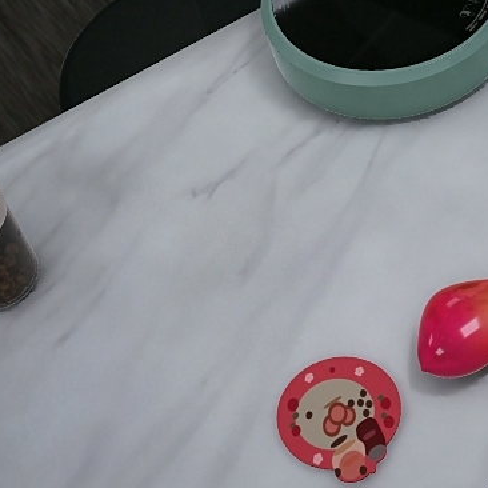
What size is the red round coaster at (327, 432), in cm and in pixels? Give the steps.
True size ≈ 10.9 cm
Opposite edges: (313, 466), (364, 360)
Apparent size = √((364 − 313)² + (466 − 360)²) = 118 px
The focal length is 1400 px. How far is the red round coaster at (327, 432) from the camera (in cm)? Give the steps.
Depth = focal length × true size / apparent size = 1400 × 10.9 / 118 = 129.3 cm
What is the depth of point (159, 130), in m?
1.471
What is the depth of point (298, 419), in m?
1.231
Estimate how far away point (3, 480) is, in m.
1.234
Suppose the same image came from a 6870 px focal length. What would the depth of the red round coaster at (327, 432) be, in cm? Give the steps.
Depth = focal length × true size / apparent size = 6870 × 10.9 / 118 = 634.6 cm
